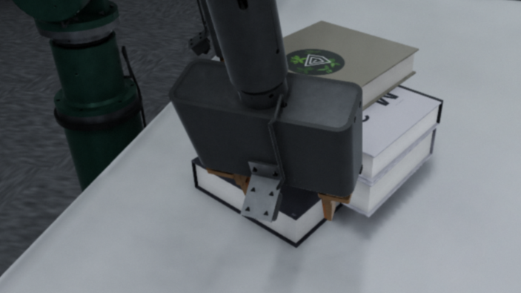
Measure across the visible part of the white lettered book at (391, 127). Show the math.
Real span ≈ 6.9 cm
Edges: (371, 104), (410, 149)
Apparent span = √((410 − 371)² + (149 − 104)²) = 60 px
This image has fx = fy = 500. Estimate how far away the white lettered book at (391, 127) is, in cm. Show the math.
Depth = focal length × real span / apparent span = 500 × 6.9 / 60 = 57.5 cm
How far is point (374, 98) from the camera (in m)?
0.60
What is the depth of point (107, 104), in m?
0.85
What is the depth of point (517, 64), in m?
1.00
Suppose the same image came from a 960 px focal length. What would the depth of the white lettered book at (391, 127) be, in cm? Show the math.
Depth = focal length × real span / apparent span = 960 × 6.9 / 60 = 110.4 cm
